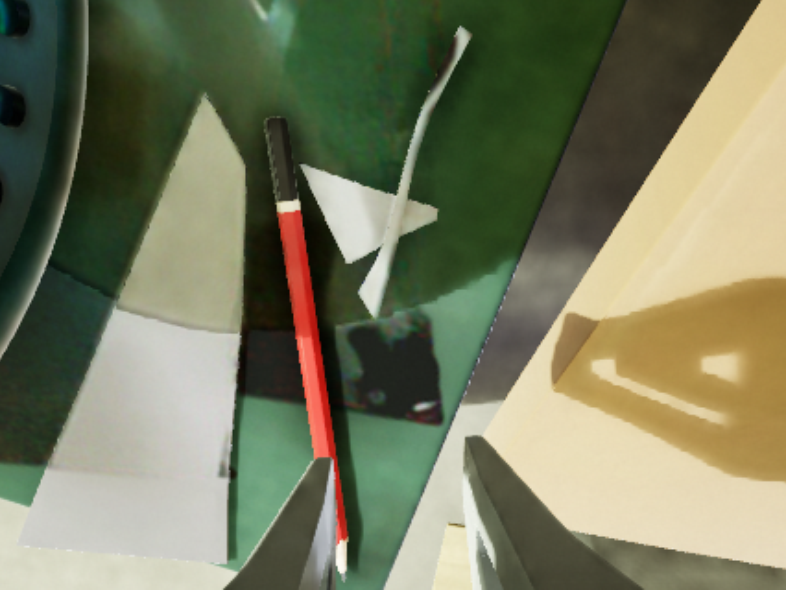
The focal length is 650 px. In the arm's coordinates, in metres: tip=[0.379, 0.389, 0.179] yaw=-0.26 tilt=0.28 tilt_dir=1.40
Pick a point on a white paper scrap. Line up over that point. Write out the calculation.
White paper scrap: pixel (358, 205)
Where the gripper would land: (396, 321)
Error right in the image ≈ -0.010 m
Error up in the image ≈ 0.038 m
Image right, in the arm's axes = (cos(yaw), sin(yaw)) = (cos(-0.26), sin(-0.26)) = (0.966, -0.257)
Image up, in the arm's axes = (-sin(yaw), cos(yaw)) = (0.257, 0.966)
Move = error right × image right + error up × image up = -0.010 × (0.966, -0.257) + 0.038 × (0.257, 0.966) = (0.000, 0.039) m
New position = tip + move = (0.379, 0.389) + (0.000, 0.039) = (0.379, 0.428) m
Length of the move = √(0.000² + 0.039²) = 0.039 m
Lined up before the move (within 0.02 m)? 0.039 ≥ 0.02, so no
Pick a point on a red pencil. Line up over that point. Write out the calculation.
Red pencil: pixel (310, 367)
Where the gripper would land: (396, 321)
Error right in the image ≈ -0.027 m
Error up in the image ≈ -0.012 m
Image right, in the arm's axes = (cos(yaw), sin(yaw)) = (cos(-0.26), sin(-0.26)) = (0.966, -0.257)
Image up, in the arm's axes = (-sin(yaw), cos(yaw)) = (0.257, 0.966)
Move = error right × image right + error up × image up = -0.027 × (0.966, -0.257) + (-0.012) × (0.257, 0.966) = (-0.029, -0.005) m
New position = tip + move = (0.379, 0.389) + (-0.029, -0.005) = (0.350, 0.384) m
Length of the move = √((-0.029)² + (-0.005)²) = 0.029 m
Lined up before the move (within 0.02 m)? 0.029 ≥ 0.02, so no
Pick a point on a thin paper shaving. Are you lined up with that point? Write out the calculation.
Thin paper shaving: pixel (379, 273)
Where the gripper would land: (396, 321)
Error right in the image ≈ -0.004 m
Error up in the image ≈ 0.016 m
Image right, in the arm's axes = (cos(yaw), sin(yaw)) = (cos(-0.26), sin(-0.26)) = (0.966, -0.257)
Image up, in the arm's axes = (-sin(yaw), cos(yaw)) = (0.257, 0.966)
Move = error right × image right + error up × image up = -0.004 × (0.966, -0.257) + 0.016 × (0.257, 0.966) = (0.000, 0.016) m
New position = tip + move = (0.379, 0.389) + (0.000, 0.016) = (0.379, 0.405) m
Length of the move = √(0.000² + 0.016²) = 0.016 m
Lined up (within 0.02 m)? 0.016 < 0.02, so yes
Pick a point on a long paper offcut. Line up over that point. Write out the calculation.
Long paper offcut: pixel (109, 478)
Where the gripper would land: (396, 321)
Error right in the image ≈ -0.093 m
Error up in the image ≈ -0.050 m
Image right, in the arm's axes = (cos(yaw), sin(yaw)) = (cos(-0.26), sin(-0.26)) = (0.966, -0.257)
Image up, in the arm's axes = (-sin(yaw), cos(yaw)) = (0.257, 0.966)
Move = error right × image right + error up × image up = -0.093 × (0.966, -0.257) + (-0.050) × (0.257, 0.966) = (-0.103, -0.024) m
New position = tip + move = (0.379, 0.389) + (-0.103, -0.024) = (0.276, 0.365) m
Length of the move = √((-0.103)² + (-0.024)²) = 0.106 m
Lined up before the move (within 0.02 m)? 0.106 ≥ 0.02, so no
